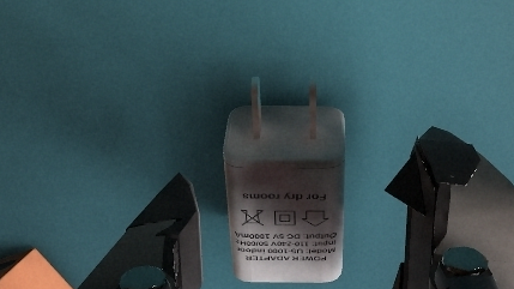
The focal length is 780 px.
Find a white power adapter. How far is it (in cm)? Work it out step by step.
Pixel: (304, 199)
Edge pixels: (281, 281), (285, 105)
Size in the image = sqrt((285 - 281)**2 + (281 - 105)**2) = 176 px
Physical size ~ 4.6 cm
Depth = focal length * physical size / size in the image = 780 * 4.6 / 176 = 20.4 cm
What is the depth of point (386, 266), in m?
0.234
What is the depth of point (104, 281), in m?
0.151
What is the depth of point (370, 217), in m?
0.223
